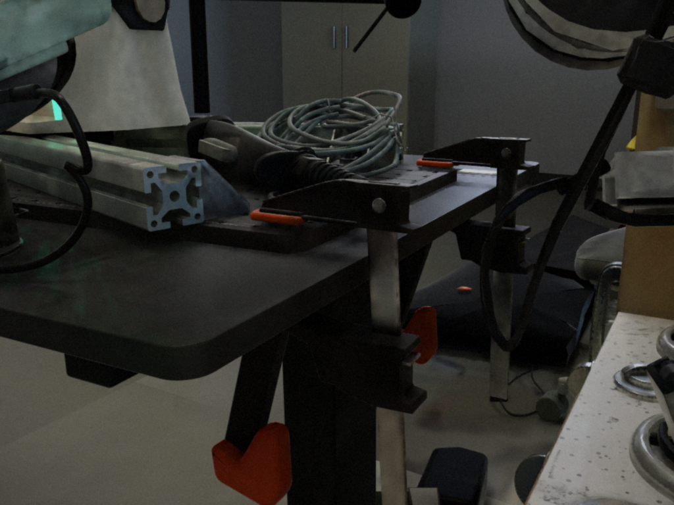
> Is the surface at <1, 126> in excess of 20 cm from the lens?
Yes.
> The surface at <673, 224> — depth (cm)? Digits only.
27.8
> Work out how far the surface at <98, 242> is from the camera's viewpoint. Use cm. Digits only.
45.3
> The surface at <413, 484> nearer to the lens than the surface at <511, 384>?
Yes.
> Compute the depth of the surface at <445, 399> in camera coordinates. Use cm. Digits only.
175.7
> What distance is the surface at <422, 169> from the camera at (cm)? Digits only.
66.0
